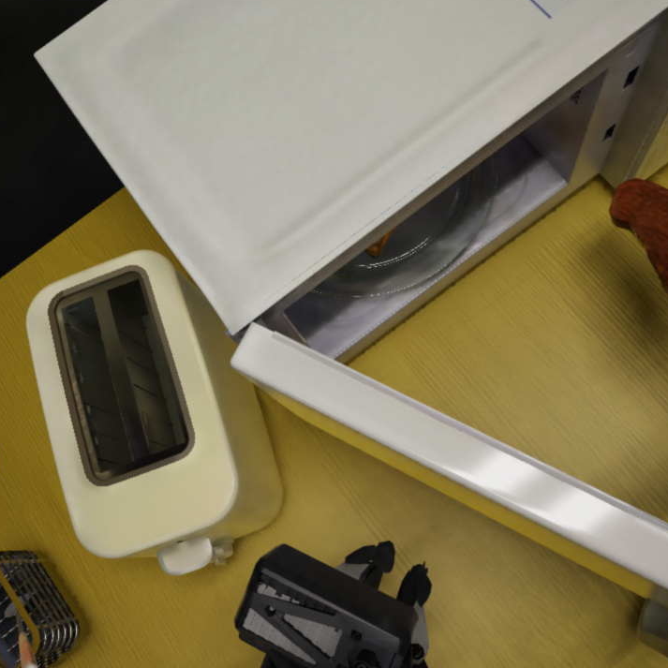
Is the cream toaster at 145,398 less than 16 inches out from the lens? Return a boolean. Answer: False
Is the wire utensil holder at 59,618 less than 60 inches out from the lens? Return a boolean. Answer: True
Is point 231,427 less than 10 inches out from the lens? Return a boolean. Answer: False
